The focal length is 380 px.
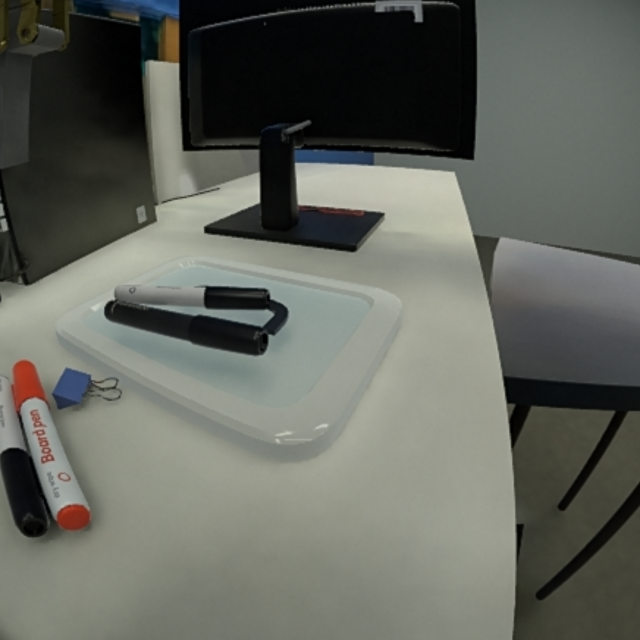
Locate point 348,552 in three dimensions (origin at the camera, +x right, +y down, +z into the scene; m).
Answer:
(0.012, 0.097, 0.137)

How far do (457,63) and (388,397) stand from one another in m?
0.421

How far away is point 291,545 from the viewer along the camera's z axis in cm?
14.0

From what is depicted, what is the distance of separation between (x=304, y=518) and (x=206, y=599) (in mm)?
56

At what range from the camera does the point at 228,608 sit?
0.113 meters

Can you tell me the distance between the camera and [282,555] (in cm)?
13.6

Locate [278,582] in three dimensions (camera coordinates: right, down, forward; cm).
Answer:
(-1.5, 10.4, 12.5)

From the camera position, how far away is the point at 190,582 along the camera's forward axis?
4.76 inches

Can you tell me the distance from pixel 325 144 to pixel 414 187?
40.7 cm

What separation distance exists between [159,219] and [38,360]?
0.413 metres

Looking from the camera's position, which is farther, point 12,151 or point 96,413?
point 96,413

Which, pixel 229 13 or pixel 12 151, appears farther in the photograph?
pixel 229 13

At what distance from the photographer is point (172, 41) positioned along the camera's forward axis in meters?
0.607

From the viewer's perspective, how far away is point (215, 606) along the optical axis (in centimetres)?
11.3

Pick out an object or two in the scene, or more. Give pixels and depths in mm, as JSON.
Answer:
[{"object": "red white marker", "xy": [68, 511], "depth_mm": 123}, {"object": "black monitor", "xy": [329, 27], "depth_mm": 386}, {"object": "black marker", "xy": [151, 320], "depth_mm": 239}, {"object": "blue binder clip", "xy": [68, 386], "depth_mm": 200}]

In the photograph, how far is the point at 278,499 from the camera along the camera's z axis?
16.1cm

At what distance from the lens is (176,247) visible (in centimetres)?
46.1

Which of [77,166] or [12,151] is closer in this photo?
[12,151]
